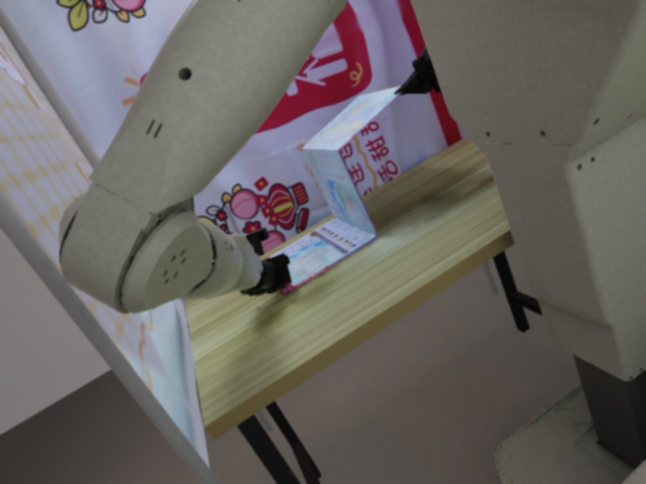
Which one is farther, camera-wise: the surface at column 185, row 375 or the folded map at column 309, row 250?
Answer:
The folded map at column 309, row 250
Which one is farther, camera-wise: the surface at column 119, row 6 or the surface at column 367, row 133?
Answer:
The surface at column 367, row 133
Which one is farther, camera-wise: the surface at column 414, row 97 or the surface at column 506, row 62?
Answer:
The surface at column 414, row 97
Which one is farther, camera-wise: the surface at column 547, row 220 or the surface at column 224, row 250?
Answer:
The surface at column 547, row 220
